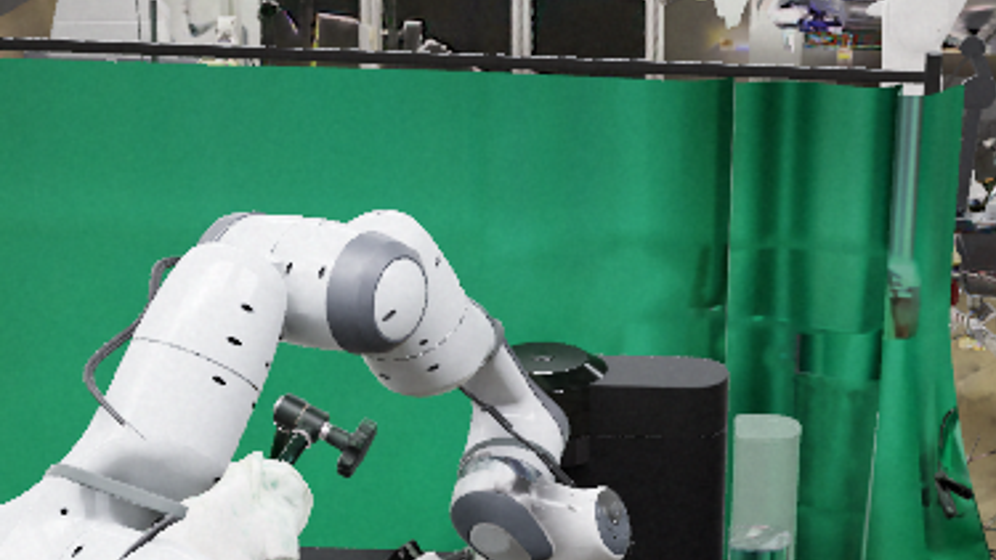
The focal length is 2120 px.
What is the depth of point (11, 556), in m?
1.634
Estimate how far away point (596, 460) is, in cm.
239.3
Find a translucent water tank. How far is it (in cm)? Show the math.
Location: (755, 484)
Edge pixels: (733, 509), (796, 512)
Size in the image = sqrt((796 - 733)^2 + (512 - 509)^2) = 63 px
Real size ≈ 7.3 cm
Distance = focal length * real size / size in the image = 2120 * 7.3 / 63 = 245.7 cm
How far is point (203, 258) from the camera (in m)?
1.699
